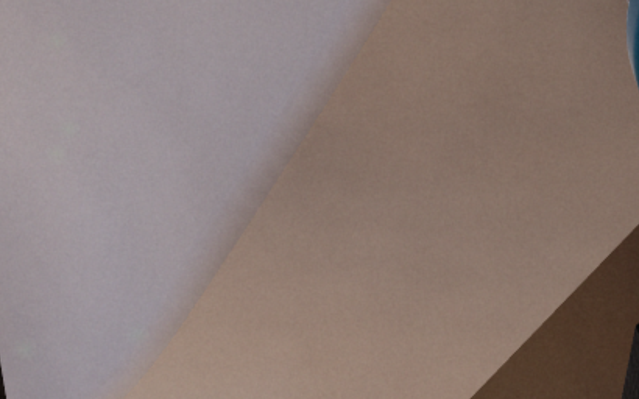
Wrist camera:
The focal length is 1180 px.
Query: Give me the depth of the spot at column 273, row 326.
Result: 31.5 cm
Query: Please determine whether the spot at column 544, row 122 is closer to the camera than the spot at column 593, row 340.
Result: yes
Query: depth of the spot at column 504, row 273
Result: 30.1 cm
Query: Tell me the distance from the viewpoint to the spot at column 583, row 353.
Result: 76.2 cm
Query: please estimate depth for the spot at column 616, row 374
Result: 76.2 cm
Query: What depth does the camera see the spot at column 582, row 52 at?
Result: 25.4 cm
Query: Length of the straight line joining the spot at column 273, row 326 and the spot at column 544, row 122?
Result: 9.4 cm
